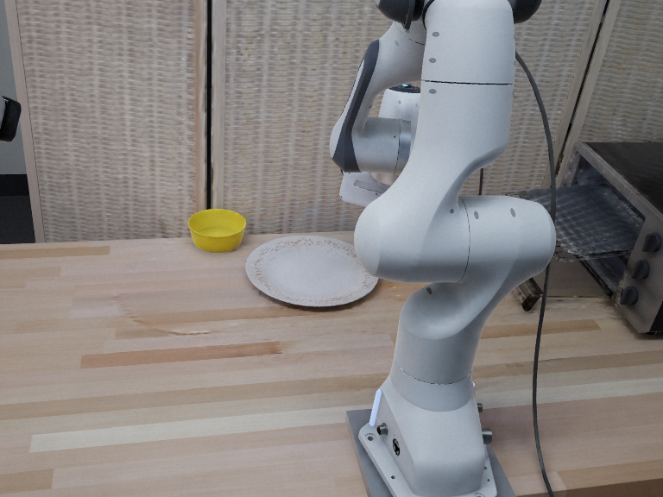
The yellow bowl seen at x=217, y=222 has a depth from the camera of 163.9 cm.
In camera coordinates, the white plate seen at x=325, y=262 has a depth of 155.9 cm.
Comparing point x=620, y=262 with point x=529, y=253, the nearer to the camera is point x=529, y=253.
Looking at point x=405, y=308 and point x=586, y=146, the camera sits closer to point x=405, y=308.
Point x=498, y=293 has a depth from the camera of 94.8 cm.
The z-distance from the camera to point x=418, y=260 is 90.3 cm.
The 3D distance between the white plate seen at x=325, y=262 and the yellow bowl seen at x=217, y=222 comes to 26.3 cm.
